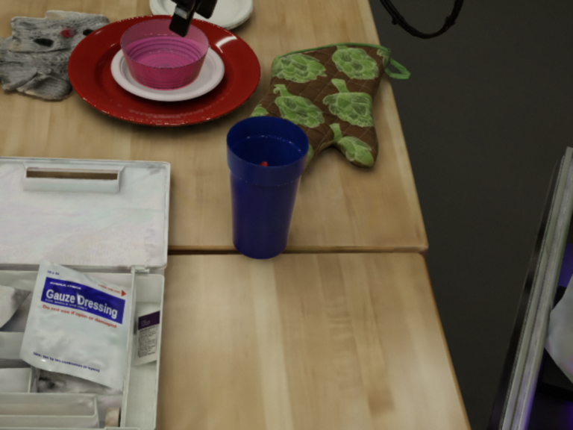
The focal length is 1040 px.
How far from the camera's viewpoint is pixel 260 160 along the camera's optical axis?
1.17 meters

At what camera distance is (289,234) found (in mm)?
1219

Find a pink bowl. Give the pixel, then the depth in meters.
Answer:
(154, 61), 1.436 meters

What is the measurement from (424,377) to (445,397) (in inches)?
1.23

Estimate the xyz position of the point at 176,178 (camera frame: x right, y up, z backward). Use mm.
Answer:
(-135, 45, -1275)

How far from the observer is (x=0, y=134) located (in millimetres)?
1310

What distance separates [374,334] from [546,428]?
0.834ft

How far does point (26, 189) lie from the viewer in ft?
4.01

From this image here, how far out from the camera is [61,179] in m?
1.22

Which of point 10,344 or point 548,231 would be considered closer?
point 10,344

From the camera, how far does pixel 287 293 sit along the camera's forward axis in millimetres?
1148

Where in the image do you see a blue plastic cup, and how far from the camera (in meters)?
[254,219], 1.134 meters

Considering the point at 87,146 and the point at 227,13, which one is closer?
the point at 87,146

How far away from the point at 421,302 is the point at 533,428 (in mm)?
207

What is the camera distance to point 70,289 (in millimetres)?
1054

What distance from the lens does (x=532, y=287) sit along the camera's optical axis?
4.354ft

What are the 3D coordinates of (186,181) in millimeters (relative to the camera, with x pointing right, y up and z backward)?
(-122, 41, -1272)

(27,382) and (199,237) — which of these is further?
(199,237)

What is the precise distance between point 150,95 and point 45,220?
0.26 m

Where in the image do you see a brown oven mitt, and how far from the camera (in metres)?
(299,89), 1.384 metres
